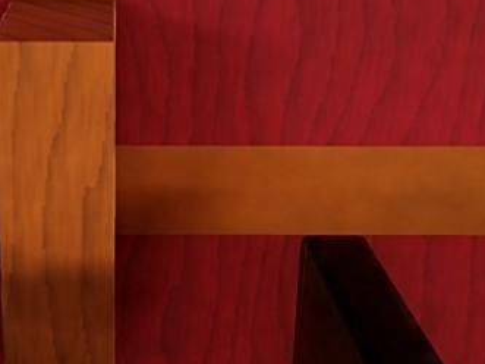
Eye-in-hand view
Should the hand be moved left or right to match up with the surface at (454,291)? right
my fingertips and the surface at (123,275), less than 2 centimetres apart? no
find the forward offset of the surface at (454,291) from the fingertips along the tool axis 2.8 centimetres
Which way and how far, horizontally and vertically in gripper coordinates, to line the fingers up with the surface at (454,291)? 5.5 centimetres right and 1.4 centimetres down
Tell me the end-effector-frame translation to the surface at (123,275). 0.4 centimetres right, 1.1 centimetres down and 2.8 centimetres forward
